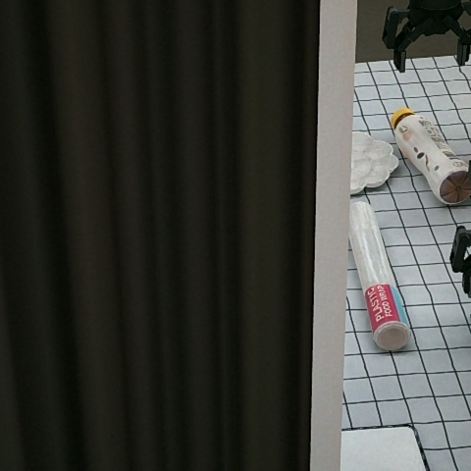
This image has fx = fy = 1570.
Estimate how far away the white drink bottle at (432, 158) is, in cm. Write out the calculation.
True span ≈ 5.7 cm
Edge pixels: (418, 169), (448, 146)
Span in pixels = √((448 - 418)² + (169 - 146)²) = 38 px
Distance = focal length × true span / span in pixels = 1570 × 5.7 / 38 = 235.5 cm
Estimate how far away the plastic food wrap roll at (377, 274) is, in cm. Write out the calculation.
True span ≈ 4.5 cm
Edge pixels: (360, 280), (391, 271)
Span in pixels = √((391 - 360)² + (280 - 271)²) = 32 px
Distance = focal length × true span / span in pixels = 1570 × 4.5 / 32 = 220.8 cm
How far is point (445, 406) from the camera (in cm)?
200.7
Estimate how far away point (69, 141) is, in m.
1.17
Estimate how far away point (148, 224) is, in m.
1.20
